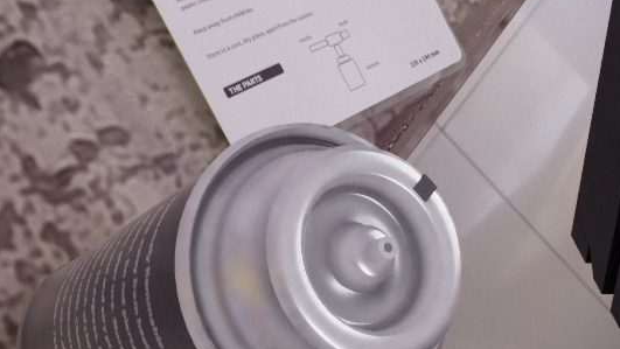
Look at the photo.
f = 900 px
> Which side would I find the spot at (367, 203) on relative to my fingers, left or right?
right
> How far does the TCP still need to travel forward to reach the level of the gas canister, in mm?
68
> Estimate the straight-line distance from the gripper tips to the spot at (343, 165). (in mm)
104
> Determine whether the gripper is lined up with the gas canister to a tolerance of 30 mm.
No.
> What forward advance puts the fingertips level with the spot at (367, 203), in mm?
89
